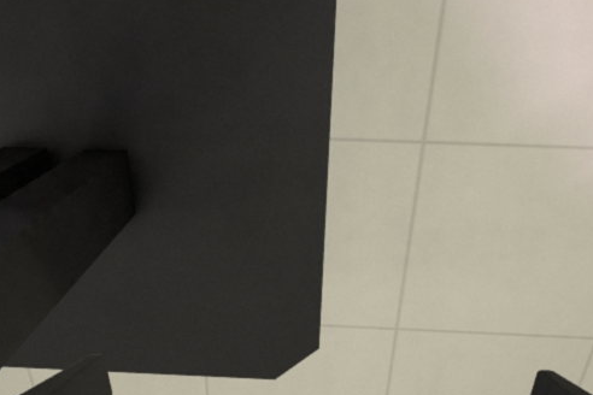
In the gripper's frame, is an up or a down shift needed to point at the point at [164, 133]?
down

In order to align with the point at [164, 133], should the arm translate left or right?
left

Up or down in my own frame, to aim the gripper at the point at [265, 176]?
down

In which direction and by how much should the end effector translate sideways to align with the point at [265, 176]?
left by 58 mm

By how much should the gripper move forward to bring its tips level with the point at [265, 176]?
406 mm

